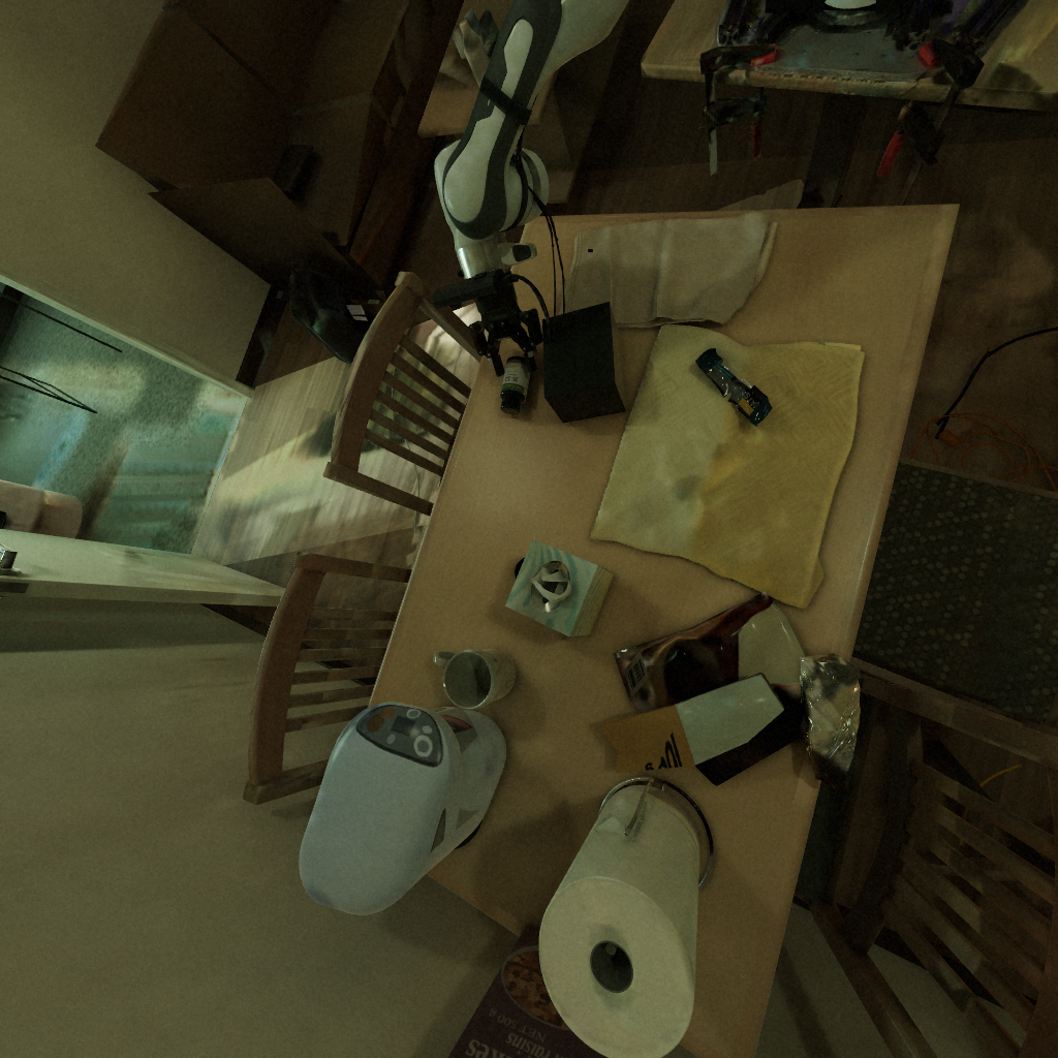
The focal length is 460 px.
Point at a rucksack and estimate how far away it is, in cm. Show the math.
Position in the image: (332, 313)
Opposite edges: (307, 330), (341, 288)
Apparent size = sqrt((341 - 307)^2 + (330 - 288)^2) = 54 px
Actual size ≈ 23.9 cm
Depth = focal length * actual size / apparent size = 460 * 23.9 / 54 = 203.6 cm
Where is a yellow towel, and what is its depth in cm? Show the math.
Position in the image: (705, 453)
Opposite edges: (703, 566), (775, 344)
Apparent size = sqrt((775 - 703)^2 + (566 - 344)^2) = 233 px
Actual size ≈ 38.3 cm
Depth = focal length * actual size / apparent size = 460 * 38.3 / 233 = 75.6 cm
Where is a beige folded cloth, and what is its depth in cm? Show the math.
Position in the image: (695, 253)
Opposite edges: (566, 282), (767, 265)
Apparent size = sqrt((767 - 566)^2 + (282 - 265)^2) = 202 px
Actual size ≈ 36.2 cm
Depth = focal length * actual size / apparent size = 460 * 36.2 / 202 = 82.4 cm
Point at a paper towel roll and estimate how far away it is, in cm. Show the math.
Position in the image: (598, 899)
Opposite edges: (542, 918), (697, 924)
Apparent size = sqrt((697 - 542)^2 + (924 - 918)^2) = 155 px
Actual size ≈ 15.8 cm
Depth = focal length * actual size / apparent size = 460 * 15.8 / 155 = 46.9 cm
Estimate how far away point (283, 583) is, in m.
2.085
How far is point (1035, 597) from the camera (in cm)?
83.2
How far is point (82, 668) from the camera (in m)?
1.213
